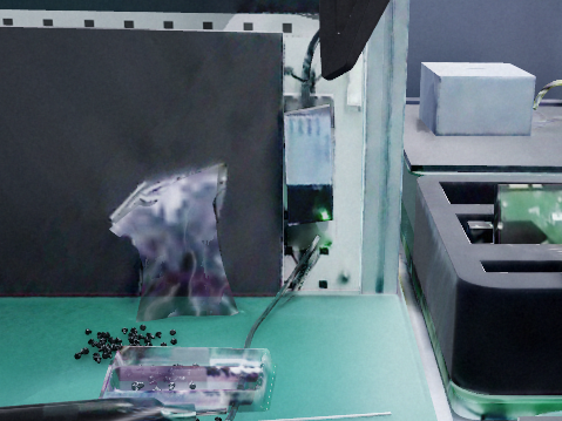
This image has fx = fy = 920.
The point at (469, 149) appears at a camera distance of 1.23m.
Seen from the camera, the point at (529, 140) lies at a depth of 1.29m.
Judging by eye, the crumpled plastic bag at (191, 260) is 0.93m from the camera.
The Euclidean distance from the crumpled plastic bag at (191, 260) to the point at (338, 43) measures 0.64m.
The z-distance from the camera to the point at (559, 0) is 1.59m.
